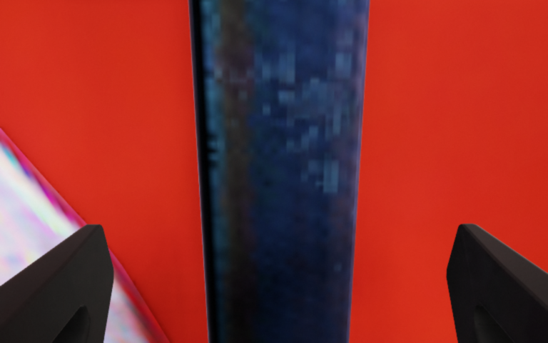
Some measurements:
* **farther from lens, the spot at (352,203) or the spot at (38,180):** The spot at (38,180).
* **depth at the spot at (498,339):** 9.1 cm.
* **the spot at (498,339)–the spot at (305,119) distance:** 5.2 cm.
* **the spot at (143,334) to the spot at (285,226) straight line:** 11.9 cm.
